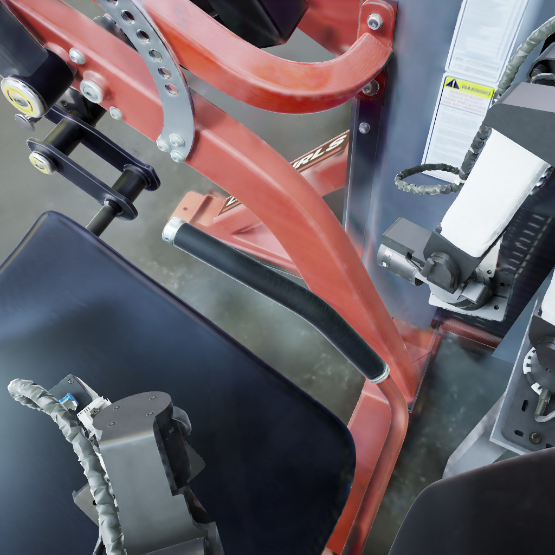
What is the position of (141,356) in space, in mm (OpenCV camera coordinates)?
(-166, 96, 715)

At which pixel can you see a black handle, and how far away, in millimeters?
(243, 268), 754 millimeters

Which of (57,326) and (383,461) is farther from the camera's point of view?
(383,461)

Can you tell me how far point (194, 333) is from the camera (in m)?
0.740

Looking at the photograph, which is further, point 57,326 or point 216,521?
point 57,326

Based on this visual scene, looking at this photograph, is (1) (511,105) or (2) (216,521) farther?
(2) (216,521)

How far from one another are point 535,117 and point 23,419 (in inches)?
23.55

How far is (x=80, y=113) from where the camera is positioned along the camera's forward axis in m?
1.135

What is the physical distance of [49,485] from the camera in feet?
2.092

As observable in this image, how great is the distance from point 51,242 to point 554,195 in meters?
0.752

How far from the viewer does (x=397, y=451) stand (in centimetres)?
84.9

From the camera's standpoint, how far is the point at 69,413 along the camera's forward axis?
330mm

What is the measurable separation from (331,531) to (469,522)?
0.939 ft

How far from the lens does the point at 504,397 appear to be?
0.707 metres

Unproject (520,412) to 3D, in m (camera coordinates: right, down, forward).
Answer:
(0.282, 0.157, 0.681)

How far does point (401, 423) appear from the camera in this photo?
0.861 metres

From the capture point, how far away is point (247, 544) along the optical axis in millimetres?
651

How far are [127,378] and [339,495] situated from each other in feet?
0.943
